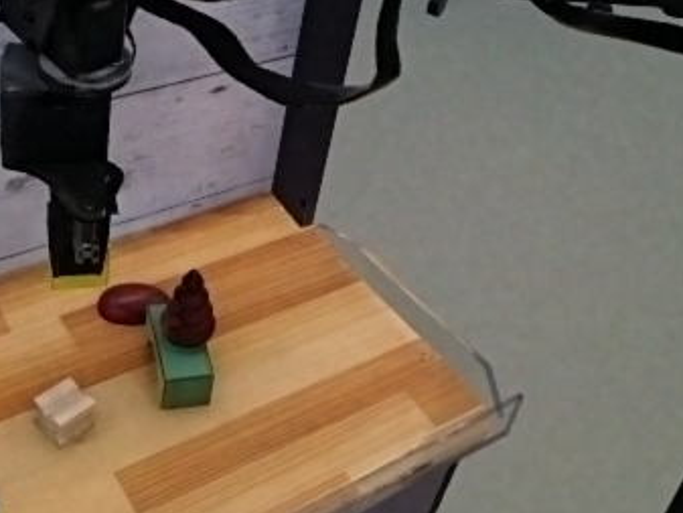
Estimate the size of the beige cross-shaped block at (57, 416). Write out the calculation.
True size: about 3.4 cm
Opposite edges: (39, 429), (89, 396)
Size in the image = sqrt((89 - 39)^2 + (429 - 396)^2) = 60 px
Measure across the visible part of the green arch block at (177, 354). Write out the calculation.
True size: about 3.0 cm
Opposite edges: (156, 359), (206, 348)
Size in the image = sqrt((206 - 156)^2 + (359 - 348)^2) = 51 px
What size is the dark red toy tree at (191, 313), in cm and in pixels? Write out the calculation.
True size: about 4.0 cm
Opposite edges: (175, 346), (205, 288)
Size in the image = sqrt((205 - 175)^2 + (346 - 288)^2) = 65 px
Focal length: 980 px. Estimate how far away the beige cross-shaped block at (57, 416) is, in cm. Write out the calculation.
Depth = focal length * true size / size in the image = 980 * 3.4 / 60 = 55.5 cm
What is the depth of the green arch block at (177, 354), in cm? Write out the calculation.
Depth = focal length * true size / size in the image = 980 * 3.0 / 51 = 57.6 cm
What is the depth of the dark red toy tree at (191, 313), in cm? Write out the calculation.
Depth = focal length * true size / size in the image = 980 * 4.0 / 65 = 60.3 cm
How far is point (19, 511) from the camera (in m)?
0.518
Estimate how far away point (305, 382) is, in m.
0.608
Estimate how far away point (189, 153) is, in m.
0.667
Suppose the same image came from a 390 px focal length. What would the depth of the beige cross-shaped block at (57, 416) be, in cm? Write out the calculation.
Depth = focal length * true size / size in the image = 390 * 3.4 / 60 = 22.1 cm
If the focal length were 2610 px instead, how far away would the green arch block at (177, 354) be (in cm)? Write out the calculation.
Depth = focal length * true size / size in the image = 2610 * 3.0 / 51 = 153.5 cm
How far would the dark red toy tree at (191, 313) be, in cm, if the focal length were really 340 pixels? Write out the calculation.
Depth = focal length * true size / size in the image = 340 * 4.0 / 65 = 20.9 cm
